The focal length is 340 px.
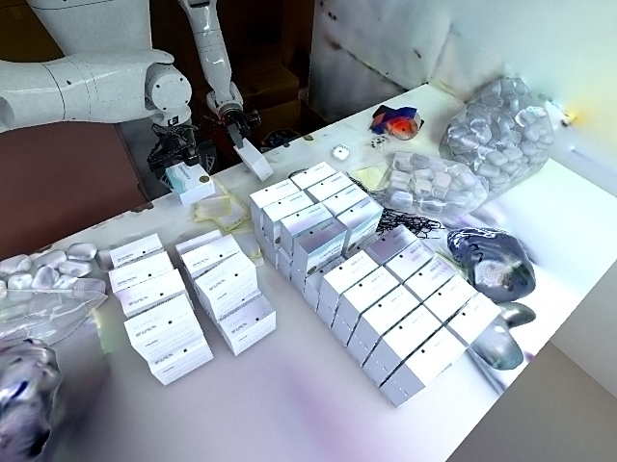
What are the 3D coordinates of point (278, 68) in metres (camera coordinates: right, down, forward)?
(-0.162, -0.866, 1.834)

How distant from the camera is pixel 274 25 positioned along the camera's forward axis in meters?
1.68

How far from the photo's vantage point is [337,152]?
109.3 cm

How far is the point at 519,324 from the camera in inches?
30.15

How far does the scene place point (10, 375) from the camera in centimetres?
58.7

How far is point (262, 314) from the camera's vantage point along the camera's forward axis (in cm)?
67.6

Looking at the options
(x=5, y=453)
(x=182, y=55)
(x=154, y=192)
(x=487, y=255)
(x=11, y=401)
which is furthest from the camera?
(x=182, y=55)

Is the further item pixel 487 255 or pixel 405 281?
pixel 487 255

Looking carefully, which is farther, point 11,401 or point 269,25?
point 269,25

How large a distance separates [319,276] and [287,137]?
1175 millimetres

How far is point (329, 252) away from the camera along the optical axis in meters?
0.72

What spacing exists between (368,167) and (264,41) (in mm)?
1054

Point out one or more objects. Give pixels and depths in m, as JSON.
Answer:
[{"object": "stacked box", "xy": [428, 363], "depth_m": 0.552}, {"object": "wrapped earphone case", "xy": [92, 283], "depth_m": 0.753}]

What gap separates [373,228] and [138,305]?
1.653 feet

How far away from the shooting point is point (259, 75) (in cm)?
178.0

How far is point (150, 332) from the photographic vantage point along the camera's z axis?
0.55m

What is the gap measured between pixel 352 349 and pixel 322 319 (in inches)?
3.79

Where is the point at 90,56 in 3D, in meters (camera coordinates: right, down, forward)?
(-0.338, -0.271, 0.532)
